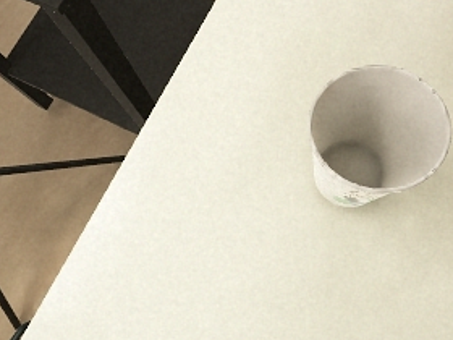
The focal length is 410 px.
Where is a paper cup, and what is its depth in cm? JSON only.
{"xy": [395, 133], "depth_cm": 31.2}
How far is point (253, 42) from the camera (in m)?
0.406
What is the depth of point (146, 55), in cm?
112.2
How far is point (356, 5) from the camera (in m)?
0.402
